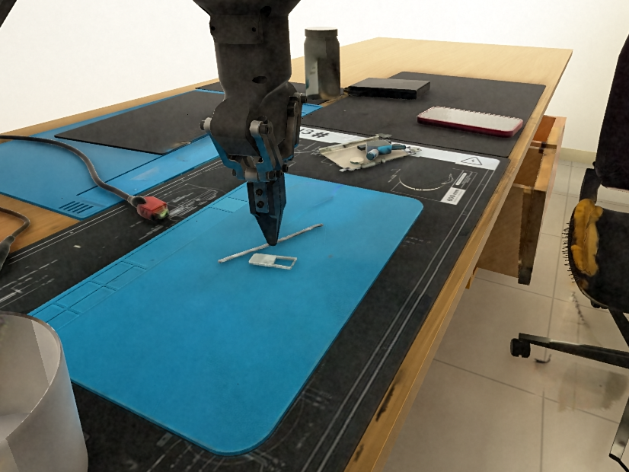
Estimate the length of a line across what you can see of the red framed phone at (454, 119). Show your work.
Actual size ≈ 15.4 cm
Endpoints: (420, 114), (519, 129)
Size in pixels = √((519 - 420)² + (129 - 114)²) = 100 px
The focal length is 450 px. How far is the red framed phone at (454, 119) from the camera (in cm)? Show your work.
Distance from the camera = focal length × actual size / size in pixels = 450 × 15.4 / 100 = 69.3 cm
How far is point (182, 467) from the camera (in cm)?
21.4
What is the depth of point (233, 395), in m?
0.248
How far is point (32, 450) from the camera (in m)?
0.159
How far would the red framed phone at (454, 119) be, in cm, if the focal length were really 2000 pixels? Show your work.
Distance from the camera = focal length × actual size / size in pixels = 2000 × 15.4 / 100 = 308.0 cm
